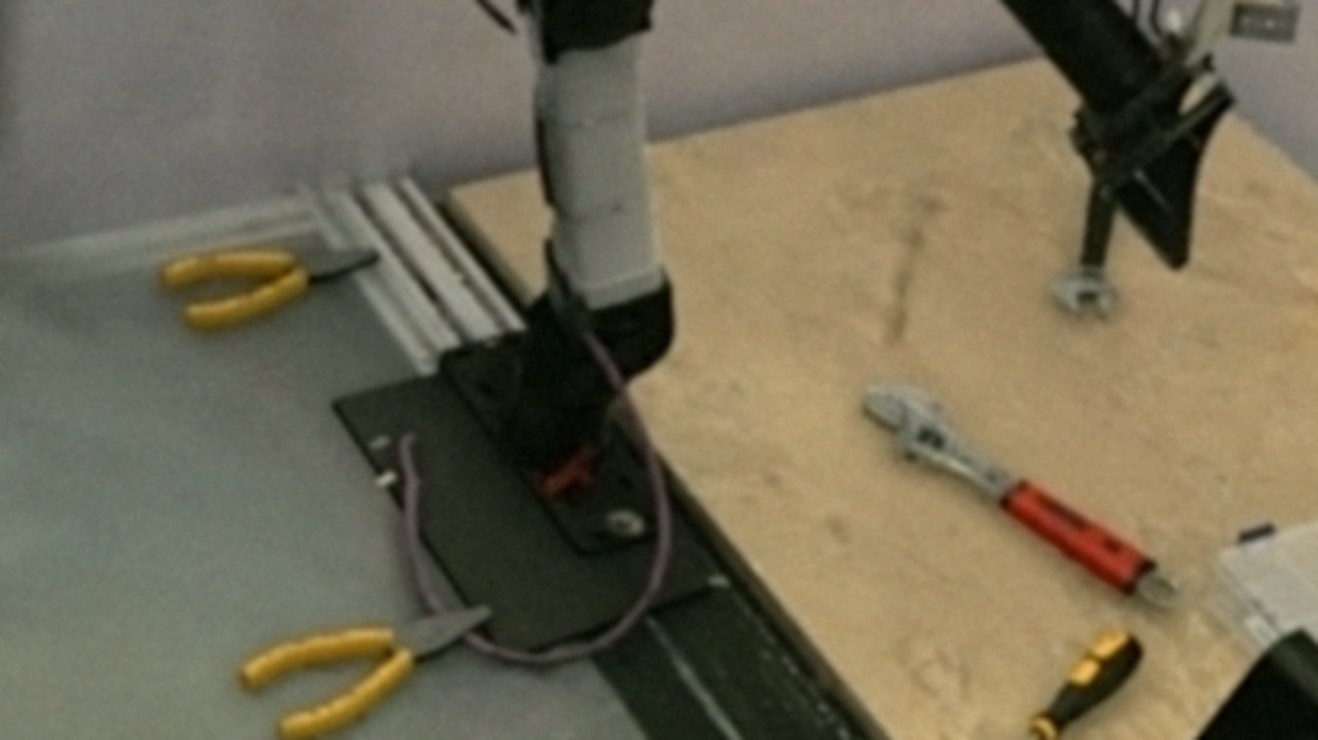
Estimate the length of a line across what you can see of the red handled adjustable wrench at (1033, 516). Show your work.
Actual span ≈ 25.0 cm
Edges: (865, 393), (1163, 611)
Span in the image = √((1163 - 865)² + (611 - 393)²) = 369 px
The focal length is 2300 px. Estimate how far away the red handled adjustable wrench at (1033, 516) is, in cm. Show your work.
Distance = focal length · actual span / span in the image = 2300 · 25.0 / 369 = 155.8 cm
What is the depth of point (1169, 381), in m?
1.677
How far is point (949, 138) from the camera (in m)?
1.877
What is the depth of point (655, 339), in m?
1.391
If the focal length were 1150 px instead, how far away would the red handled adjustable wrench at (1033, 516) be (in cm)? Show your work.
Distance = focal length · actual span / span in the image = 1150 · 25.0 / 369 = 77.9 cm
